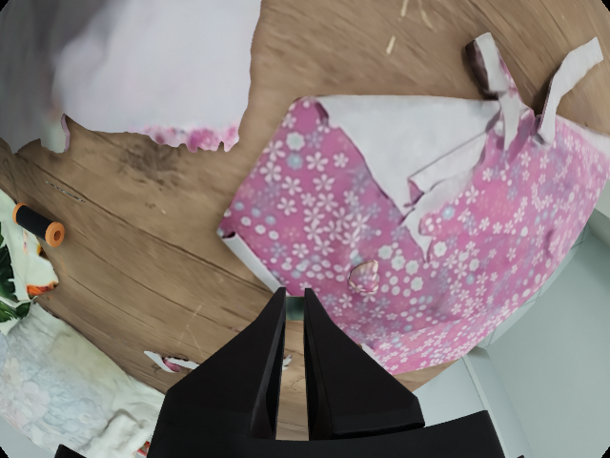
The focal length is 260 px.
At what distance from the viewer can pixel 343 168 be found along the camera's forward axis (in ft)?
0.402

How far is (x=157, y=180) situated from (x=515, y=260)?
9.79 inches

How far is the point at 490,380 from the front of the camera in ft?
4.067

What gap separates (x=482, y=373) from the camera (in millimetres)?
1265

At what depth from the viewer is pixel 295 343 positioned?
0.625 ft

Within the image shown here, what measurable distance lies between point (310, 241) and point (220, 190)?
56 millimetres

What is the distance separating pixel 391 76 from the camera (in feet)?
0.334

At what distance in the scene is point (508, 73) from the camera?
8.7 centimetres

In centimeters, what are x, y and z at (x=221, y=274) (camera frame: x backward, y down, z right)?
(-15.6, 2.9, -5.3)

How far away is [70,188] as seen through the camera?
124 millimetres

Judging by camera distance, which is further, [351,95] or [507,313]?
[507,313]

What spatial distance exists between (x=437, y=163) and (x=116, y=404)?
16.34 inches

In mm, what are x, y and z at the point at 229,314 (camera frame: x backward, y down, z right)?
(-174, 62, -55)

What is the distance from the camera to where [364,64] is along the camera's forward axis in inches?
3.92

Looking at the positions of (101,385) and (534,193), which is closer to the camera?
(534,193)

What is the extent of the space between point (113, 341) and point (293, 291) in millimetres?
218

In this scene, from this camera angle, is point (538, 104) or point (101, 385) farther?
point (101, 385)

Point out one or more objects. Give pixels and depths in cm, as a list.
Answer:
- black thread spool (56, 234): 13.3 cm
- small pink fabric scrap (364, 277): 14.8 cm
